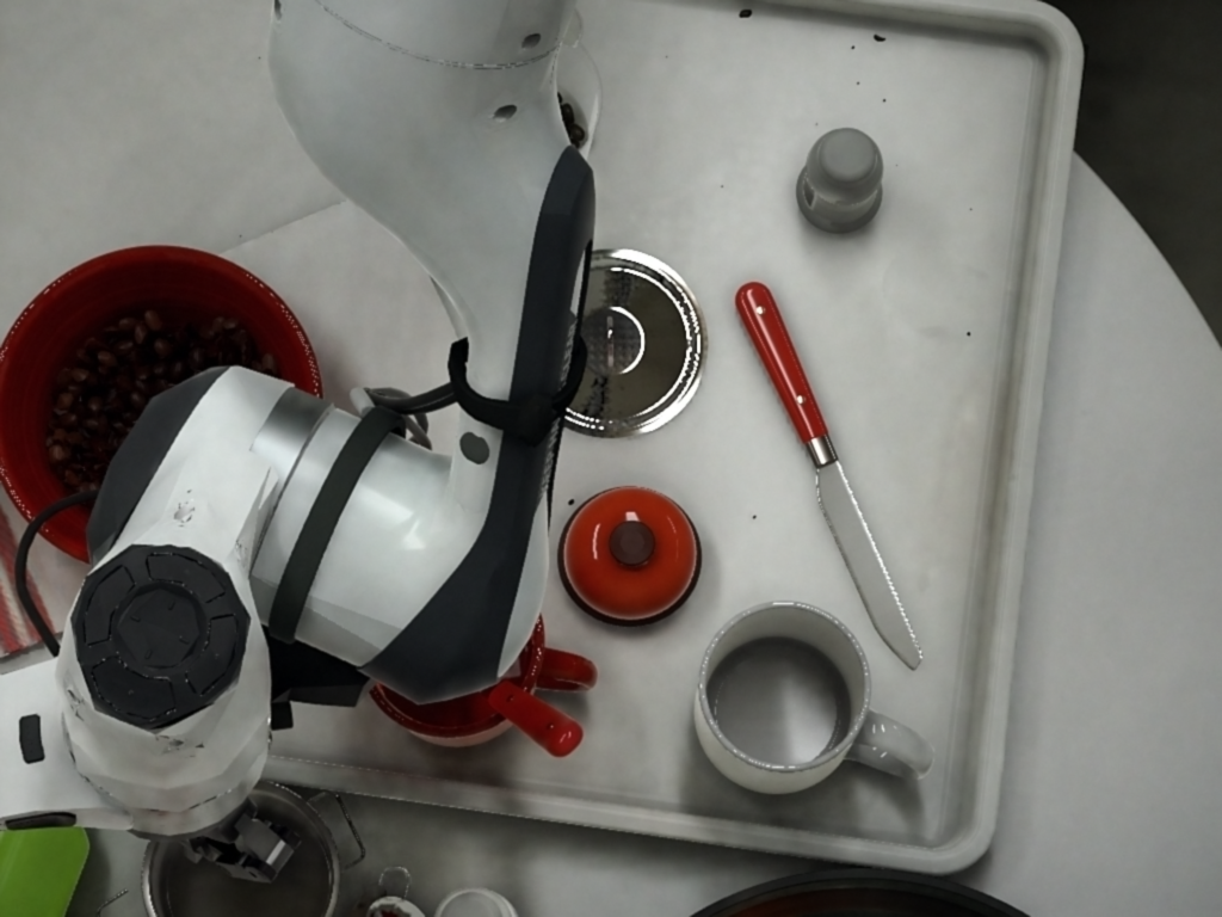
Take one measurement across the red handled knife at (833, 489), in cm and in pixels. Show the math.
Real size ≈ 20.9 cm
Edge pixels: (746, 283), (908, 667)
Size in the image = √((908 - 746)² + (667 - 283)²) = 417 px
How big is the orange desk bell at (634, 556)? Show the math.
Real size ≈ 7.1 cm
Edge pixels: (557, 556), (701, 556)
Size in the image = 701 - 557 = 144 px
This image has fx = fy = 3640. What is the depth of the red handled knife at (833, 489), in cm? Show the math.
Depth = focal length · real size / size in the image = 3640 · 20.9 / 417 = 182.4 cm
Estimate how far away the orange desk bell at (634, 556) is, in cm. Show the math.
Depth = focal length · real size / size in the image = 3640 · 7.1 / 144 = 179.5 cm
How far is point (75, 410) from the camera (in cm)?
181.1
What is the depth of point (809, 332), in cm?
183.5
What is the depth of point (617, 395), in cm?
182.4
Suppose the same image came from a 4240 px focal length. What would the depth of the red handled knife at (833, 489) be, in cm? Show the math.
Depth = focal length · real size / size in the image = 4240 · 20.9 / 417 = 212.5 cm
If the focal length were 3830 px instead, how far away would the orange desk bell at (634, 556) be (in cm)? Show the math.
Depth = focal length · real size / size in the image = 3830 · 7.1 / 144 = 188.8 cm
